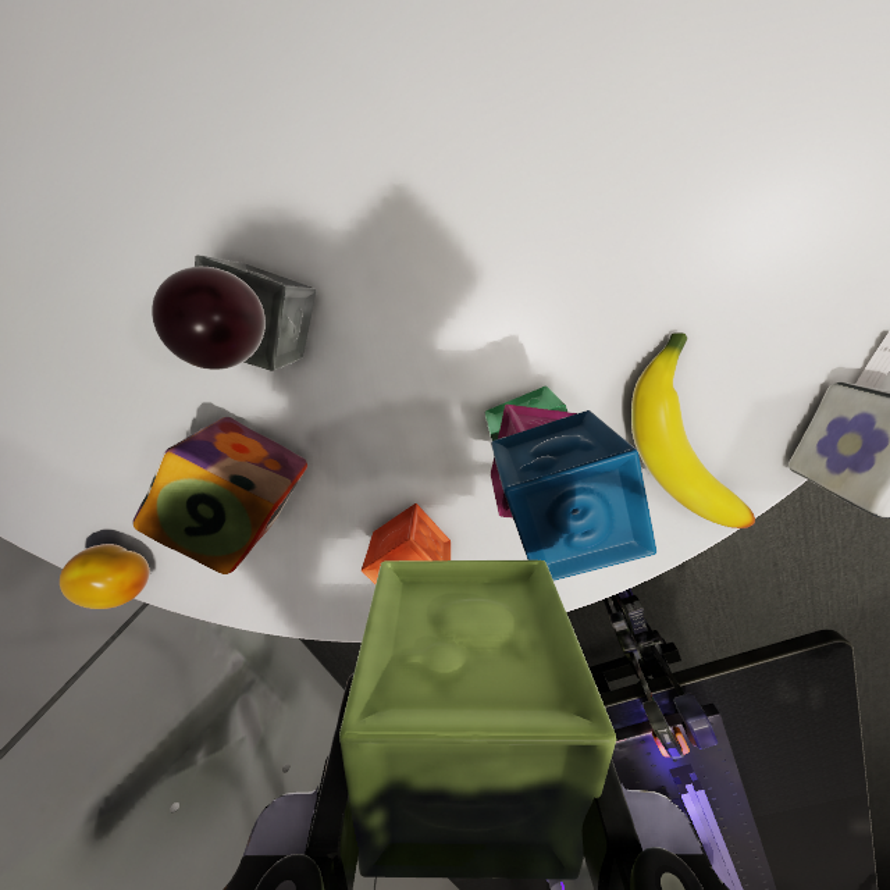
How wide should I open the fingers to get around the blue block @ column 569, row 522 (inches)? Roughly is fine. 2 inches
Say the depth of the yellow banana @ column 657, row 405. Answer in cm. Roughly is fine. 27 centimetres
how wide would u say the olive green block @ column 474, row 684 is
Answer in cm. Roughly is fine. 5 centimetres
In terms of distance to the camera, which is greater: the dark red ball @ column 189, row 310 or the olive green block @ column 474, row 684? the dark red ball
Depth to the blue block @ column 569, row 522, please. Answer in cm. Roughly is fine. 16 centimetres
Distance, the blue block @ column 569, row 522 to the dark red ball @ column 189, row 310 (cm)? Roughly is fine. 20 centimetres
